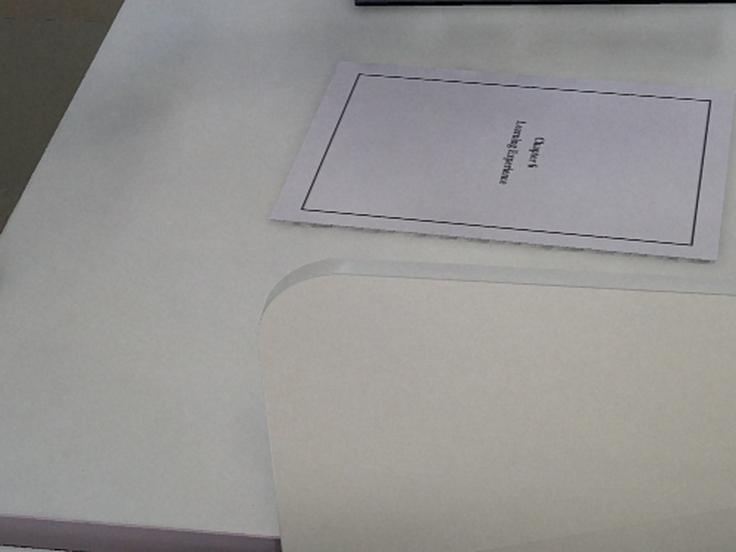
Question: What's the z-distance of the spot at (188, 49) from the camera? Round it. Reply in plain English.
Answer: The distance from the camera to the spot at (188, 49) is 1.4 metres.

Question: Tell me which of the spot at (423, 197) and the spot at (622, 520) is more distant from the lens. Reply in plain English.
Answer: Depth comparison of the spot at (423, 197) and the spot at (622, 520): the farther is the spot at (423, 197).

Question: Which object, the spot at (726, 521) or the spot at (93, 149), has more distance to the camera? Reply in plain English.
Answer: Depth comparison of the spot at (726, 521) and the spot at (93, 149): the farther is the spot at (93, 149).

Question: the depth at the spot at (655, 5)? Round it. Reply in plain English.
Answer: From where the picture was taken, the spot at (655, 5) is about 1.4 metres away.

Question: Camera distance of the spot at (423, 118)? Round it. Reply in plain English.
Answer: Relative to the camera, the spot at (423, 118) sits at a depth of 1.3 metres.

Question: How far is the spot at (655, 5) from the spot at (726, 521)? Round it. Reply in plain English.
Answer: The actual distance between the spot at (655, 5) and the spot at (726, 521) is close to 0.6 metres.

